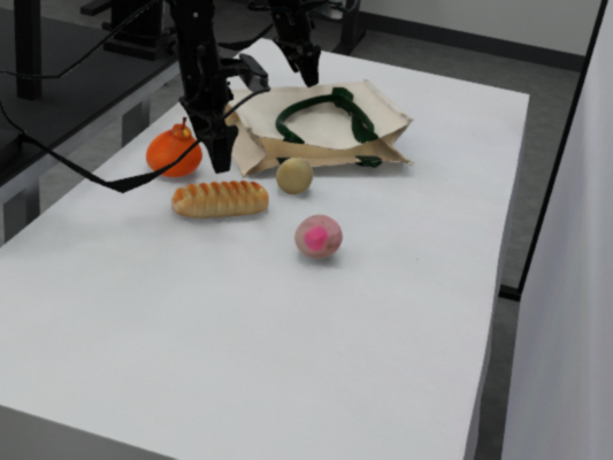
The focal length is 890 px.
<question>Is it the peach @ <315, 234> or the brown potato @ <290, 181> that's farther from the camera?</question>
<answer>The brown potato</answer>
<question>For this image, determine the depth of the ridged bread @ <191, 197>.</question>
<answer>1.31 m</answer>
<question>How far is the spot at <140, 5> away from the brown potato @ <290, 181>?</question>
<answer>0.50 m</answer>
<question>In three-dimensional space, how far apart are the ridged bread @ <191, 197> and the peach @ <315, 234>?</question>
<answer>0.21 m</answer>
<question>Please report the distance between the lens and the spot at <89, 441>.</question>
<answer>0.92 m</answer>
<question>Please report the distance between the lens and the spot at <94, 450>.</question>
<answer>0.92 m</answer>
<question>Is the spot at <277, 23> more than 2 m from where the picture was taken?</question>
<answer>No</answer>
<question>Between the spot at <89, 441> and the spot at <277, 23>, how far is it?</question>
<answer>0.84 m</answer>
